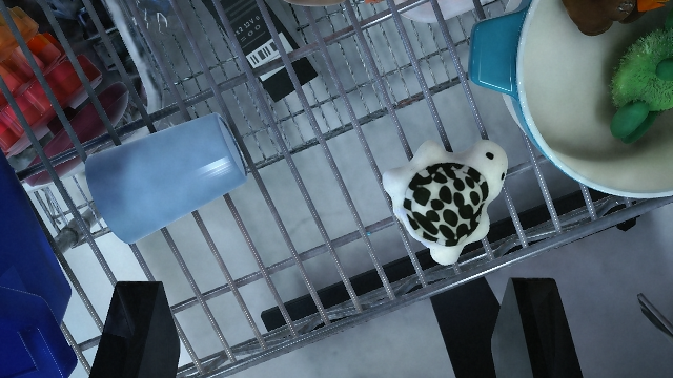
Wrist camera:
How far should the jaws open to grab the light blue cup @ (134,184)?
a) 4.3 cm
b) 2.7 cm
a
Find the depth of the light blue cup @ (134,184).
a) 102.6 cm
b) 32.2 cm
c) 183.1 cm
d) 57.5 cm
b
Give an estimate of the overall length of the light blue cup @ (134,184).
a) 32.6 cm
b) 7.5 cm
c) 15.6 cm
b
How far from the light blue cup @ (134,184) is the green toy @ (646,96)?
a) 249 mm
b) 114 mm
a
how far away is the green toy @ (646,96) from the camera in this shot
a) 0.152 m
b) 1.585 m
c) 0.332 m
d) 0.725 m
c
